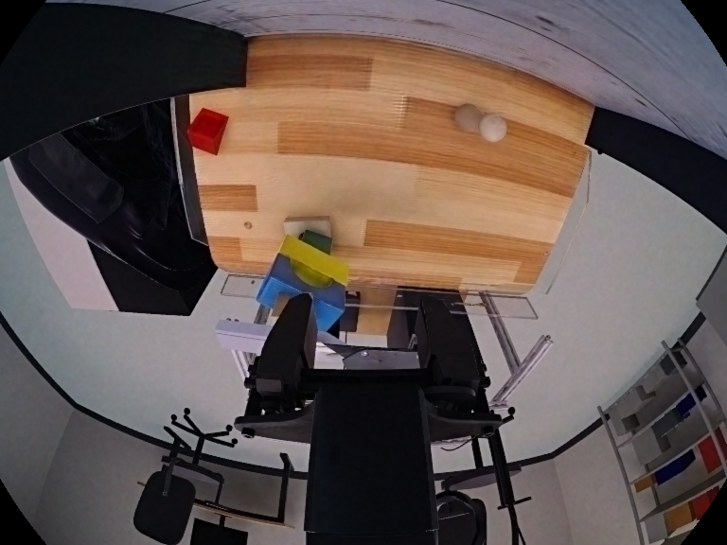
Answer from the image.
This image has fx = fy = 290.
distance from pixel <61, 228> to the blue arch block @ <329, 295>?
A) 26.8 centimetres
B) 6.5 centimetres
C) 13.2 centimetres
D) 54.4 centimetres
D
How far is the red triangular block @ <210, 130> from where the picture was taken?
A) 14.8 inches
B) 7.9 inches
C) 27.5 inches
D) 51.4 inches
B
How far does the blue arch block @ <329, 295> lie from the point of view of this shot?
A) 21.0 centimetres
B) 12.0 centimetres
A
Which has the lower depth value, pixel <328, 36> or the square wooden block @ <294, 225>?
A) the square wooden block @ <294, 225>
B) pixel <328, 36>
B
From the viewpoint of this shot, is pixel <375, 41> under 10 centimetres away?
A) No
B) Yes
A
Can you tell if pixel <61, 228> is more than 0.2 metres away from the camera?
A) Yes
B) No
A
